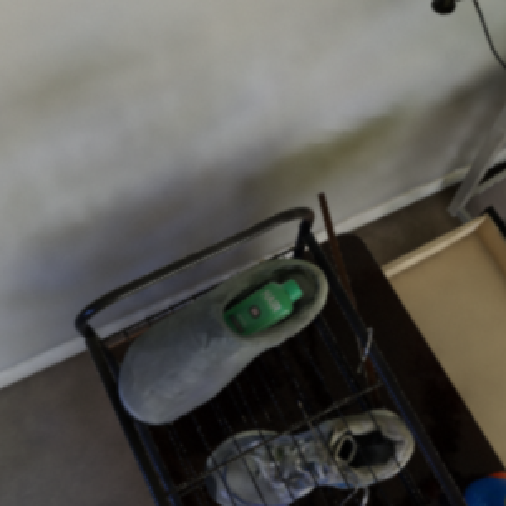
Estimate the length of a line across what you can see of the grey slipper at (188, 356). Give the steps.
True size ≈ 26.7 cm
Opposite edges: (121, 407), (312, 263)
Size in the image = sqrt((312 - 121)^2 + (407 - 263)^2) = 239 px
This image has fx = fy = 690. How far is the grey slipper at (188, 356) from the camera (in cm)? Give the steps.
Distance from the camera = focal length * true size / size in the image = 690 * 26.7 / 239 = 77.1 cm
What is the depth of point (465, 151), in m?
1.922
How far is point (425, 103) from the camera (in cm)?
148.2
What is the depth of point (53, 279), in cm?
141.9
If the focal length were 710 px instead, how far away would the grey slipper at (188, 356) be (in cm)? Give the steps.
Distance from the camera = focal length * true size / size in the image = 710 * 26.7 / 239 = 79.3 cm
